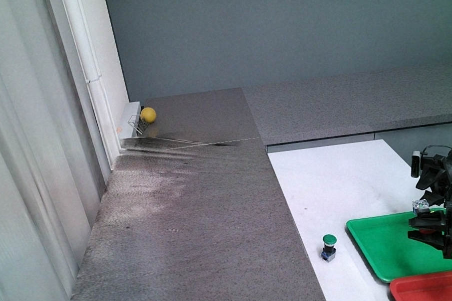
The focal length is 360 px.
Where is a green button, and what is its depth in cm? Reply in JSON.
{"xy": [328, 241], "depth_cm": 101.9}
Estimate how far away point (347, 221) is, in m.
1.148
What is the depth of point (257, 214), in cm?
111.7
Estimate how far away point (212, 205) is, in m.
1.177
